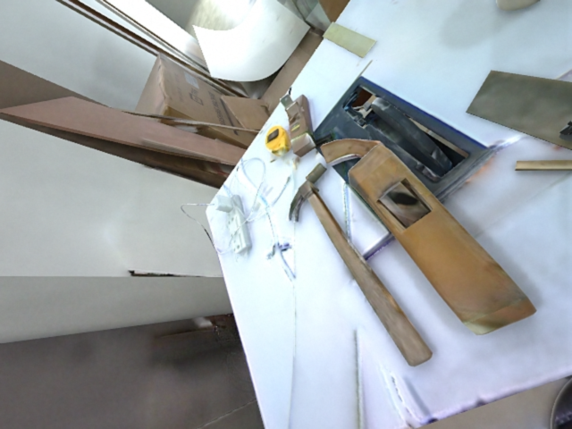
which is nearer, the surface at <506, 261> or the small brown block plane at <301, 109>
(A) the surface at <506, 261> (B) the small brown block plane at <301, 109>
A
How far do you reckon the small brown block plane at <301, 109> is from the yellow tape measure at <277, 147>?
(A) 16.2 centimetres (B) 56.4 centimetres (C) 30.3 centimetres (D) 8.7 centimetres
D
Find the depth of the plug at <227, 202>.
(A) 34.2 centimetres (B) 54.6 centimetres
B
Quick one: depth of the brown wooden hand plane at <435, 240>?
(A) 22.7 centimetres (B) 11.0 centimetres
A
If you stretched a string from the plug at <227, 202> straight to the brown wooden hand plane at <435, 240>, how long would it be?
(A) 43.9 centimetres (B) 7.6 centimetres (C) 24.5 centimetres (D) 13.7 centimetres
A
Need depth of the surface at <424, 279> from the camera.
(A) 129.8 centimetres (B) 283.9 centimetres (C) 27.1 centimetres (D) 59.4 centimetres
C
